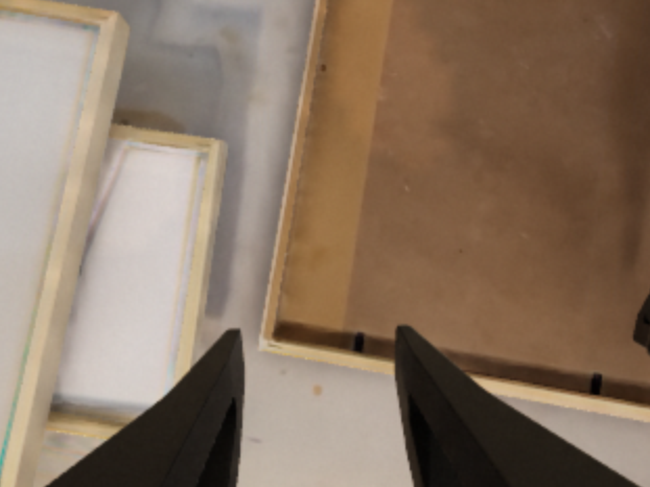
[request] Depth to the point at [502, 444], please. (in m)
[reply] 0.069 m
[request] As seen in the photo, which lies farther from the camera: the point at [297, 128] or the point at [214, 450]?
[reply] the point at [297, 128]
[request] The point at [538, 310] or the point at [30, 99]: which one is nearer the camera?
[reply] the point at [30, 99]
